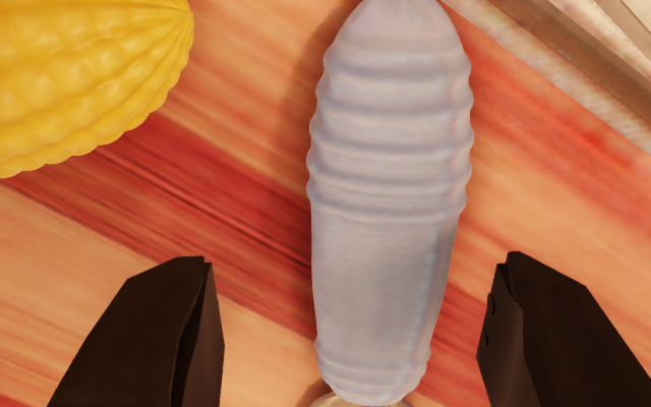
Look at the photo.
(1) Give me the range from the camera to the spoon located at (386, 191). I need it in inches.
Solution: Close to 4.1 inches.
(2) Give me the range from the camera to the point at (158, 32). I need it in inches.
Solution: Close to 3.2 inches.
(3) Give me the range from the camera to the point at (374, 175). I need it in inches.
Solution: Close to 4.1 inches.
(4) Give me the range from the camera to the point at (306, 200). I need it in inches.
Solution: Close to 5.0 inches.
